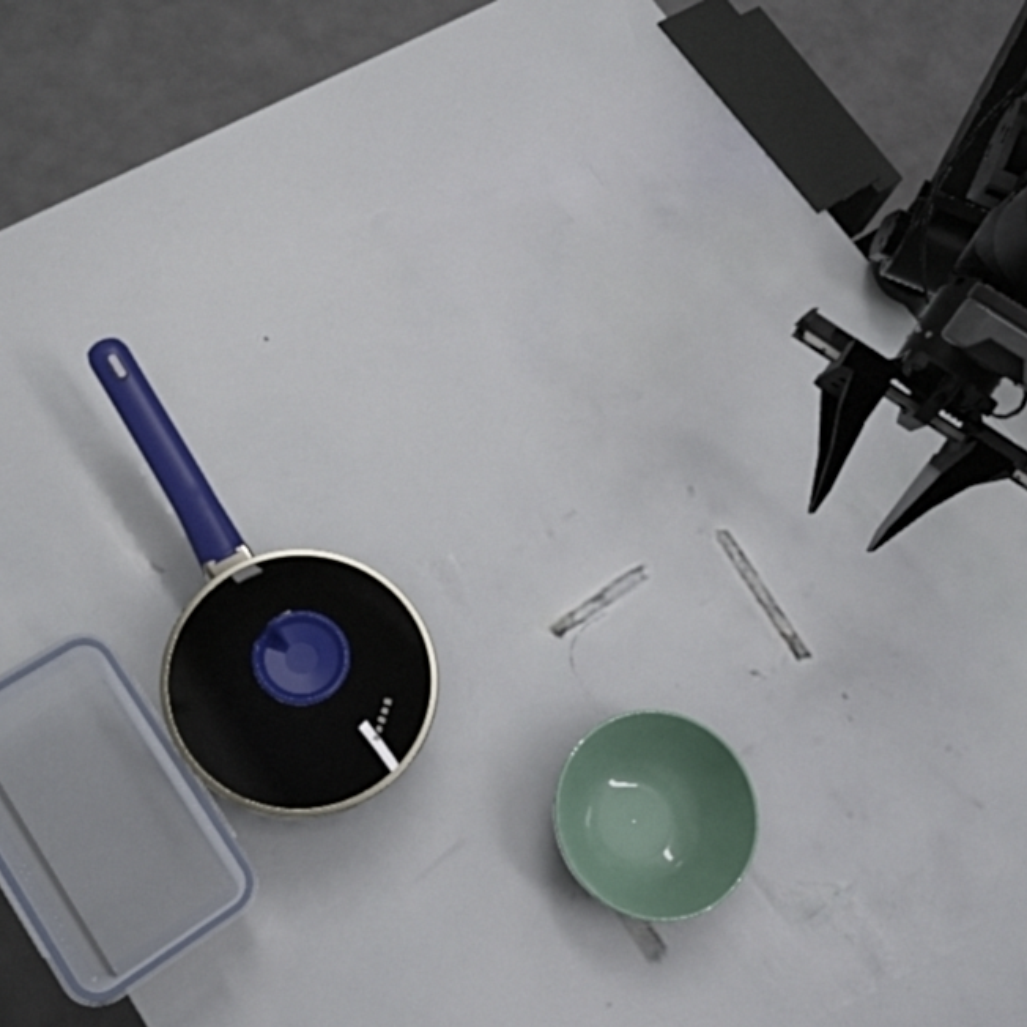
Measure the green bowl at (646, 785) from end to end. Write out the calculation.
True size ≈ 12.9 cm
Opposite edges: (562, 768), (751, 862)
Size in the image = sqrt((751 - 562)^2 + (862 - 768)^2) = 211 px
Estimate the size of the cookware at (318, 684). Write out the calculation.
True size ≈ 16.4 cm
Opposite edges: (159, 684), (439, 684)
Size in the image = 439 - 159 = 280 px
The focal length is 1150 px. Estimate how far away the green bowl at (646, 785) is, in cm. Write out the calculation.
Distance from the camera = focal length * true size / size in the image = 1150 * 12.9 / 211 = 70.3 cm
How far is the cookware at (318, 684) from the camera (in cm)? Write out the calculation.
Distance from the camera = focal length * true size / size in the image = 1150 * 16.4 / 280 = 67.4 cm
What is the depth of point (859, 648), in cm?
83.1
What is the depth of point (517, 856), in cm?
75.3
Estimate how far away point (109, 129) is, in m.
1.730
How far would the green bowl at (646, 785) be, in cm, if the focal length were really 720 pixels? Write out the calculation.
Distance from the camera = focal length * true size / size in the image = 720 * 12.9 / 211 = 44.0 cm
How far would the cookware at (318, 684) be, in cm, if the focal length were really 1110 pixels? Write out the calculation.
Distance from the camera = focal length * true size / size in the image = 1110 * 16.4 / 280 = 65.0 cm
